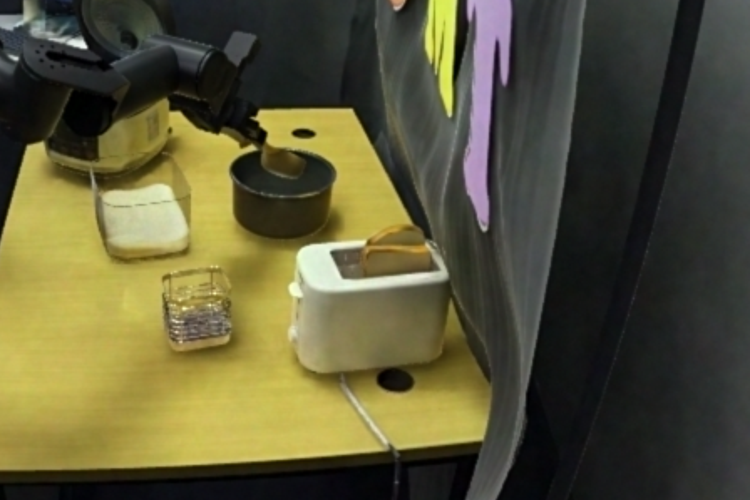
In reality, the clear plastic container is 0.2 metres wide.
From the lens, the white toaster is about 1.3 metres away.
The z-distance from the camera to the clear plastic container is 1.6 metres.
